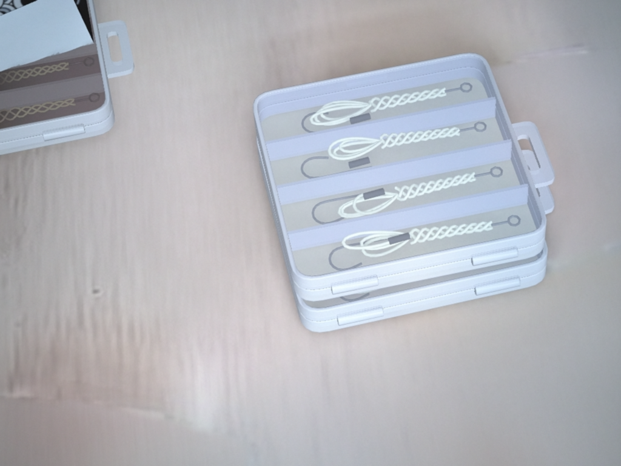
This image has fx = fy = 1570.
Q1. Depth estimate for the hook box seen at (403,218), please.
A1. 15.8 inches

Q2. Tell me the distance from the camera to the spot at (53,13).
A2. 17.6 inches

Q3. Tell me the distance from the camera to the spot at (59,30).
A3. 17.8 inches

